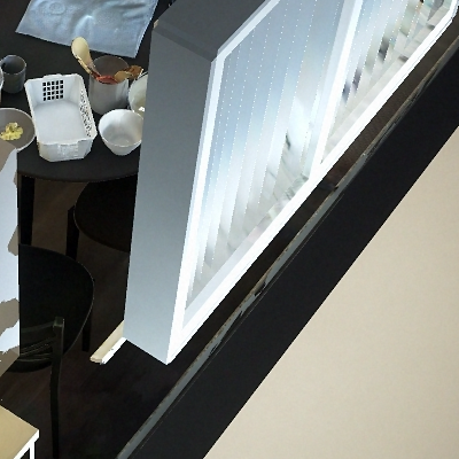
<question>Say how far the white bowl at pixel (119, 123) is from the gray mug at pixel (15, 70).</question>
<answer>about 0.42 m</answer>
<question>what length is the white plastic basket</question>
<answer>about 0.30 m</answer>
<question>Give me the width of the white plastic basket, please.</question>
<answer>about 0.19 m</answer>
